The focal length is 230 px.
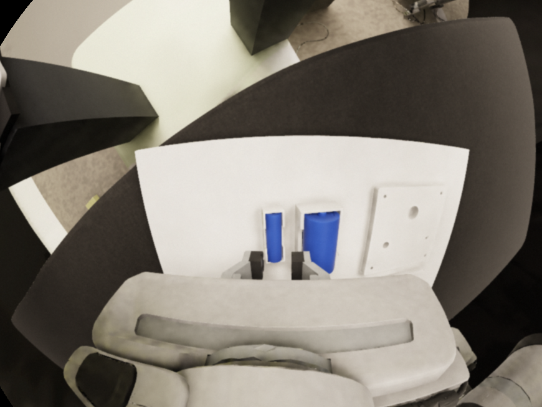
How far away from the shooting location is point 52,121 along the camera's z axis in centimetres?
20.6

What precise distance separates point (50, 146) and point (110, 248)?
239mm

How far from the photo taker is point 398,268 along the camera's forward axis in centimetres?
26.7

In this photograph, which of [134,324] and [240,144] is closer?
[134,324]

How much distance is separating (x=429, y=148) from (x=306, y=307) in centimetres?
22.3

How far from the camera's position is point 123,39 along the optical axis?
1.799ft

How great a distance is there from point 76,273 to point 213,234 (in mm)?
203

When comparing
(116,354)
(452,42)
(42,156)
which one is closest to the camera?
(116,354)

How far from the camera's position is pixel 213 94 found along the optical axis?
0.68 meters

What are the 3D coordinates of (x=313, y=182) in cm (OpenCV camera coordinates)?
(3.9, -1.9, 20.9)

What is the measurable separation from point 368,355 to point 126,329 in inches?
4.62

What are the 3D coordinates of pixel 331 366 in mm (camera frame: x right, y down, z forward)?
(24, 66, 75)

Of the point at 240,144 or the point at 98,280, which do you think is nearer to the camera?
the point at 240,144

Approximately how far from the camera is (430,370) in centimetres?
6.2

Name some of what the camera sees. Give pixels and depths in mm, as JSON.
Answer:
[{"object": "blue thin cylinder", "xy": [276, 230], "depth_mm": 202}]

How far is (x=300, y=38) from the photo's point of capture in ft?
3.02

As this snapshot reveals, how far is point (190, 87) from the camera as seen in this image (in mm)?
660

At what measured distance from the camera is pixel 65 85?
253 mm
